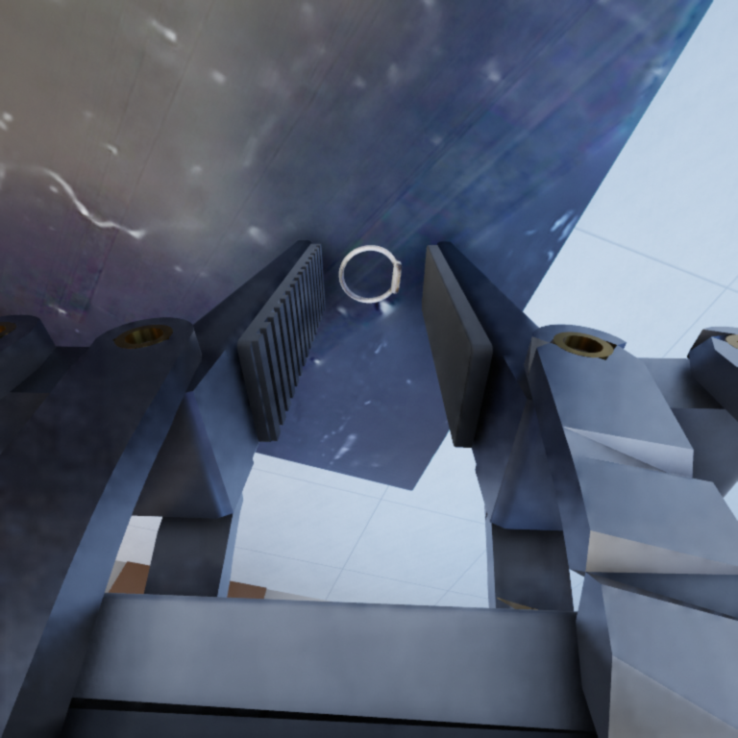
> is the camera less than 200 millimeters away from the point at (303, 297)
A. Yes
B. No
A
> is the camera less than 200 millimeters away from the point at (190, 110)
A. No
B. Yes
B
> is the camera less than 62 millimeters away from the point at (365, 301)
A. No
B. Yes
A
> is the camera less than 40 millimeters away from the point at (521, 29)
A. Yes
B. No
B
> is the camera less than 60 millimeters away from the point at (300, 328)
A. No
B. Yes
A
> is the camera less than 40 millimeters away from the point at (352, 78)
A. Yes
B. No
B
